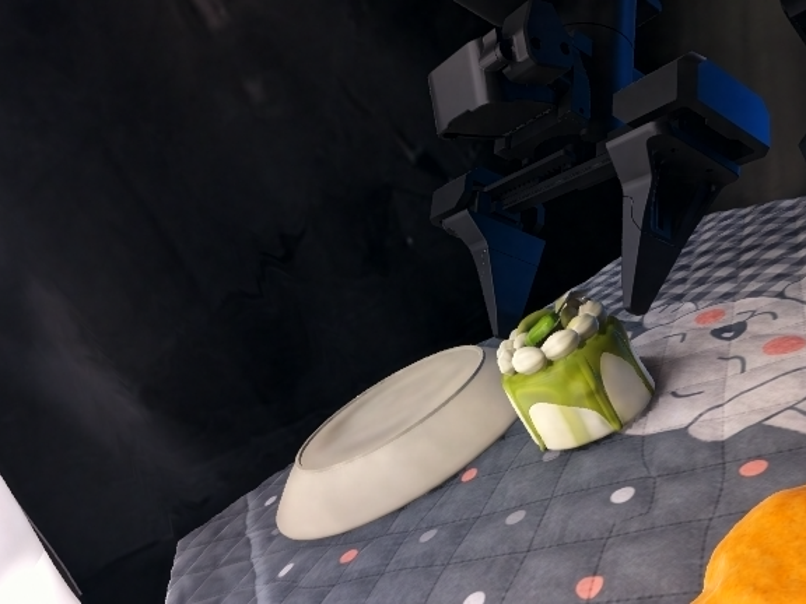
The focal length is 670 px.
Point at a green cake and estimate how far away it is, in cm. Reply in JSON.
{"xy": [571, 387], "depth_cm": 29.7}
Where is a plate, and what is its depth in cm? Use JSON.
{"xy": [449, 404], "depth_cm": 38.1}
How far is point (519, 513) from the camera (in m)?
0.281
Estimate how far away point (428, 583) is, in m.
0.270
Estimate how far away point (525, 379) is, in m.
0.308
